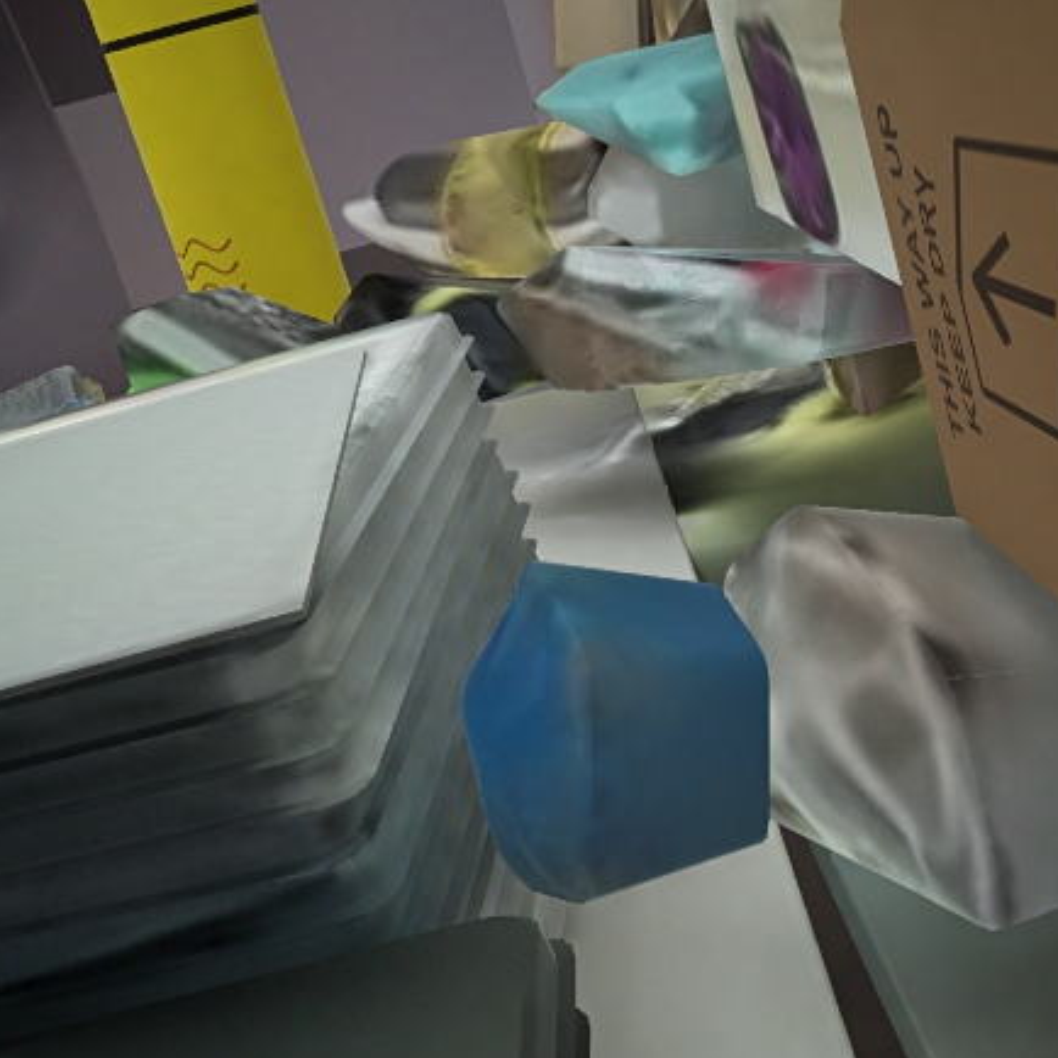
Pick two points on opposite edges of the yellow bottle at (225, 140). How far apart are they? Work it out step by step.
Real size ≈ 6.1 cm
Endpoints: (146, 168), (294, 117)
Apparent size = √((294 − 146)² + (168 − 117)²) = 157 px
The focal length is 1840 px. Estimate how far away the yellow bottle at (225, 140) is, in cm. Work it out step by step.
Distance from the camera = focal length × real size ÷ apparent size = 1840 × 6.1 ÷ 157 = 71.5 cm
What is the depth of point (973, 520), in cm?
30.6
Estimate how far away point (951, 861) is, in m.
0.274
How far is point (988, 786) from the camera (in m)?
0.274
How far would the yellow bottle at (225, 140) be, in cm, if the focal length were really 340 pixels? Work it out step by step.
Distance from the camera = focal length × real size ÷ apparent size = 340 × 6.1 ÷ 157 = 13.2 cm
